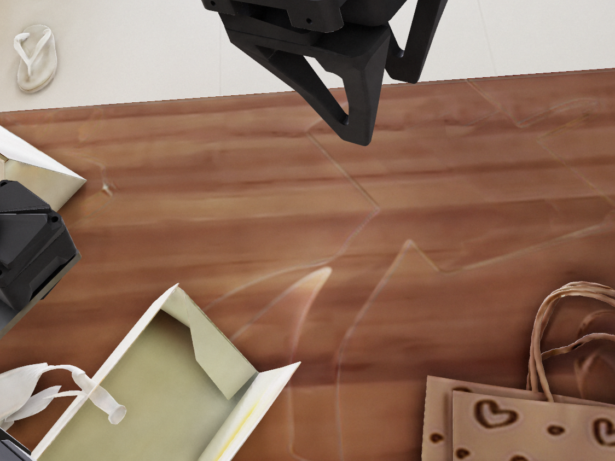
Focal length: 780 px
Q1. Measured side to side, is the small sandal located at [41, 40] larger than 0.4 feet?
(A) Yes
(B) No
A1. B

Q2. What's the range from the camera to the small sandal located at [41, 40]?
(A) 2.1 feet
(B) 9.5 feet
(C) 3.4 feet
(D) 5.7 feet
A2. D

